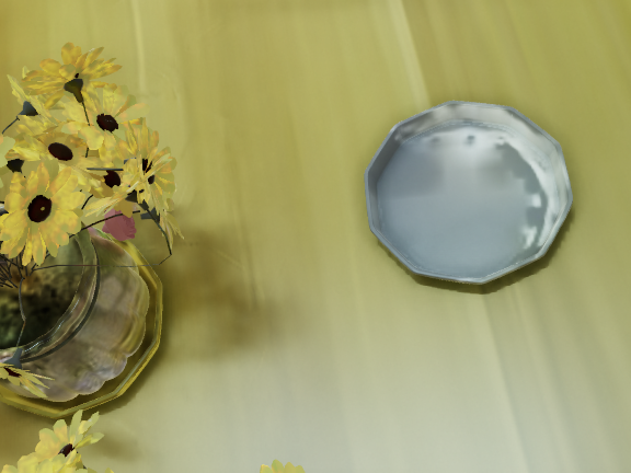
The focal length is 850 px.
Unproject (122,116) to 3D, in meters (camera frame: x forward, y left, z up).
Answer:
(0.367, 0.083, 0.051)

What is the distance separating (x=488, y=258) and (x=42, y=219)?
0.233 meters

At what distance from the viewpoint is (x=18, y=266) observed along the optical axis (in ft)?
1.337

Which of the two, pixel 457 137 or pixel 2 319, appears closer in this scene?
pixel 2 319

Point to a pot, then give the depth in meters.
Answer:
(58, 310), 0.411 meters

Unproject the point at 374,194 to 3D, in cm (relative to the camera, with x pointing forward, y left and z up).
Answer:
(47.4, -3.3, 2.3)

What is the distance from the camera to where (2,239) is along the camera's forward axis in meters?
0.307

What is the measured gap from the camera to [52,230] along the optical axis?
33.0 cm

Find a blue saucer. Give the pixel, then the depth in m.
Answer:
[477,176], 0.471 m

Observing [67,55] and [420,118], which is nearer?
[67,55]

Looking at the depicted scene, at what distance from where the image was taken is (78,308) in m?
0.400

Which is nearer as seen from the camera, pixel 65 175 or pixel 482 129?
pixel 65 175

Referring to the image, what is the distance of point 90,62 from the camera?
1.161 feet

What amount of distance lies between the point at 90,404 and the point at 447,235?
0.684 ft

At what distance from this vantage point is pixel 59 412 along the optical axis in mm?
448

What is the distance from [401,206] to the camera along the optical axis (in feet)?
1.551

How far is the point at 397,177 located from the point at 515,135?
7.1 cm

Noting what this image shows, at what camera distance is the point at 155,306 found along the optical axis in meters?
0.477
